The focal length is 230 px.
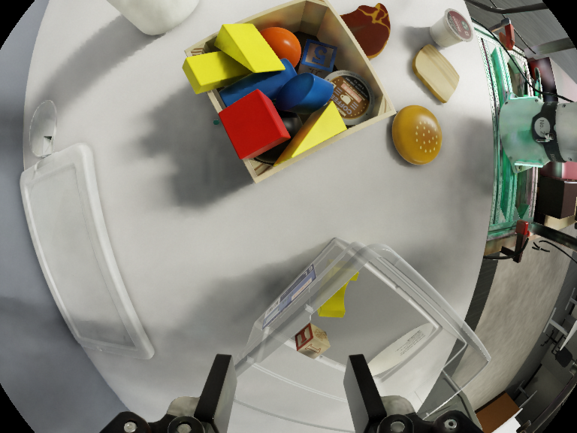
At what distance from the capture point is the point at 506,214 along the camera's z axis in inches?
14.49

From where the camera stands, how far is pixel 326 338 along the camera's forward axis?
262 millimetres

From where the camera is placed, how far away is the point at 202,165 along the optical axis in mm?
224

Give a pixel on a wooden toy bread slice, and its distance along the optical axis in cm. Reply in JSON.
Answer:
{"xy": [430, 70], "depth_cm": 20.2}

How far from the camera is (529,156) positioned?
268mm

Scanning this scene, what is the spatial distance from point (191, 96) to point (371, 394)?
274mm

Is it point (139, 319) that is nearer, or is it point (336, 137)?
point (336, 137)

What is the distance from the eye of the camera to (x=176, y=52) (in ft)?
0.624

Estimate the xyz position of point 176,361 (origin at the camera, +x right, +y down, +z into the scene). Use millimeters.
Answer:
(-180, 234, 288)

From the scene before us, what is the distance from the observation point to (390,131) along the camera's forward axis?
22.7 cm

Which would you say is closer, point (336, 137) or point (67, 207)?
point (336, 137)

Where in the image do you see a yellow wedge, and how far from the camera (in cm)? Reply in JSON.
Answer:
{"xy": [328, 114], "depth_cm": 15.8}

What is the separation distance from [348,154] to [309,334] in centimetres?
21.4

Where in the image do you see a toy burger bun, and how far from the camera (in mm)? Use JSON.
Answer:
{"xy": [408, 131], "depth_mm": 213}

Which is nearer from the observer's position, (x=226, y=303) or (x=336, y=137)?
(x=336, y=137)

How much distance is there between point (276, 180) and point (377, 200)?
0.115 m

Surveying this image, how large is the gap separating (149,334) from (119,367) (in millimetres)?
167

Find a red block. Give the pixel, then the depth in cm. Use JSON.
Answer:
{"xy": [247, 134], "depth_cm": 14.5}

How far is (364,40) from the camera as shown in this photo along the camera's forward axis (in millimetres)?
189

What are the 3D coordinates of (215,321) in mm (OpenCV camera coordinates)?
(-95, 138, 270)

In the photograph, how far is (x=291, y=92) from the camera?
0.498 feet

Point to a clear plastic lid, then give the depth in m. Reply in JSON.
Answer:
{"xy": [67, 180], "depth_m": 0.199}
